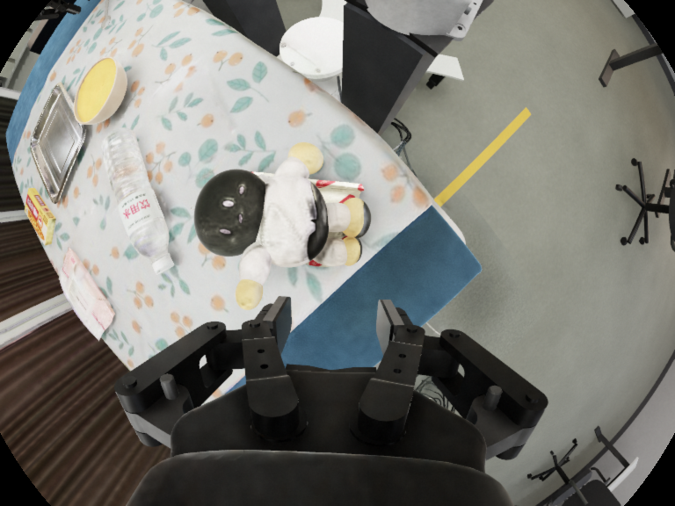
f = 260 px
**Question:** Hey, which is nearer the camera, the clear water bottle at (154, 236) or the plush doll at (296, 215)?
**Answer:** The plush doll, I think.

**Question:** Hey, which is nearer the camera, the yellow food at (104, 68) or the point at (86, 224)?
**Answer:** The yellow food at (104, 68), I think.

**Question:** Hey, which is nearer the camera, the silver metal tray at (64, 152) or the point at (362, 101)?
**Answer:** The silver metal tray at (64, 152), I think.

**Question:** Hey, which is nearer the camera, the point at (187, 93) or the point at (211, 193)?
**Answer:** The point at (211, 193), I think.

